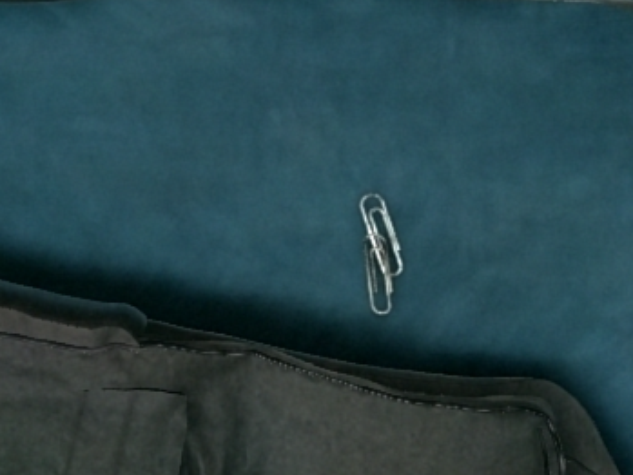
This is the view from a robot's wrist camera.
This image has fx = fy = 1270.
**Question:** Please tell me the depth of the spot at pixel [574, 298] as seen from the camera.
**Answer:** 42.6 centimetres

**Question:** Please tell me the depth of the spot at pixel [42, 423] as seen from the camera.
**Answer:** 39.3 centimetres

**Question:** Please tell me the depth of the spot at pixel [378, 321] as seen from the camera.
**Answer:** 43.2 centimetres

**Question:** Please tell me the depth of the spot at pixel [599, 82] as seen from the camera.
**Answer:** 40.1 centimetres

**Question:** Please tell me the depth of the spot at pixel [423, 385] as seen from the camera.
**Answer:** 41.1 centimetres

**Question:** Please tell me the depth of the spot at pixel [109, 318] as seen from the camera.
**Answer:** 39.4 centimetres

